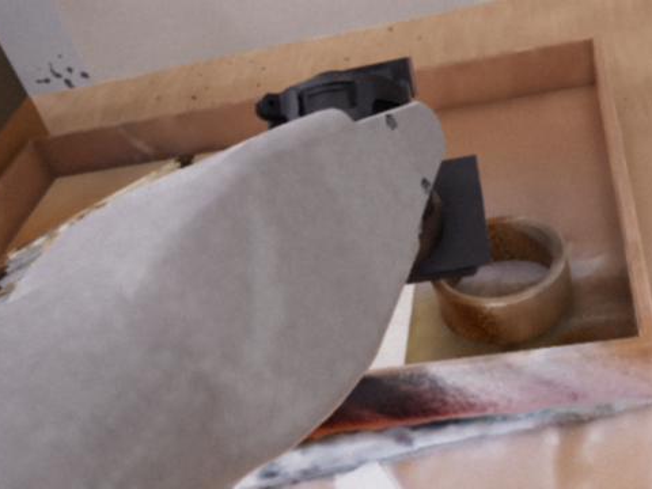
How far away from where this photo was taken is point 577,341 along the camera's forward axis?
554 millimetres

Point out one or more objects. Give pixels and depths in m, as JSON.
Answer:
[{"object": "brown tape roll", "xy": [493, 328], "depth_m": 0.562}]

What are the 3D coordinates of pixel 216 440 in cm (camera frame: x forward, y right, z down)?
(24.5, -3.1, 5.5)

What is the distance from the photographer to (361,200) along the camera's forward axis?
0.32 metres

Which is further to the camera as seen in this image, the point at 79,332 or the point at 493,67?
the point at 493,67

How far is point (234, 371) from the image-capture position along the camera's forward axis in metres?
0.25

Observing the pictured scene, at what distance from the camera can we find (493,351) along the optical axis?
1.865ft

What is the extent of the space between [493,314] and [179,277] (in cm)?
34.2

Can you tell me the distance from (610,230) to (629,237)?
0.08m

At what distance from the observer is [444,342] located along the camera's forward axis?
0.59m

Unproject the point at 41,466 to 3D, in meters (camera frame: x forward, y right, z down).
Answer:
(0.198, -0.065, 0.050)

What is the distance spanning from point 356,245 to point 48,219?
0.65 m

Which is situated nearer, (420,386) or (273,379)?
(273,379)

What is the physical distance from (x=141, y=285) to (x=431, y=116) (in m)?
0.17

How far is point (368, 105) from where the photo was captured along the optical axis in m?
0.36

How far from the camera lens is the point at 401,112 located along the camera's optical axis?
35.0 cm

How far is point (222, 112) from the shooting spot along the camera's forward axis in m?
0.88

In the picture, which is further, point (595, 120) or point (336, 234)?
point (595, 120)
